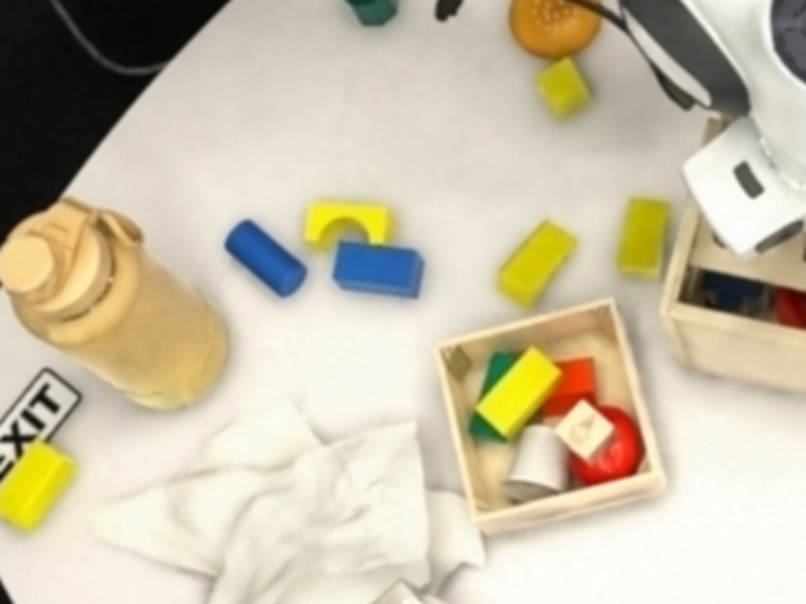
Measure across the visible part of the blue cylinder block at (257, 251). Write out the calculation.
Physical span ≈ 6.6 cm
Opposite edges: (231, 229), (298, 286)
Span in the image = √((298 − 231)² + (286 − 229)²) = 88 px
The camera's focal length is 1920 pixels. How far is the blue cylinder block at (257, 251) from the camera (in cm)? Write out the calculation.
Depth = focal length × physical span ÷ span in the image = 1920 × 6.6 ÷ 88 = 144.0 cm
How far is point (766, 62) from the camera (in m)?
0.929
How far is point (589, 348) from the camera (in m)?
1.384
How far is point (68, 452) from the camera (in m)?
1.438
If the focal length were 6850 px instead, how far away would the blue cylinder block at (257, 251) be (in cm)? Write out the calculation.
Depth = focal length × physical span ÷ span in the image = 6850 × 6.6 ÷ 88 = 513.8 cm
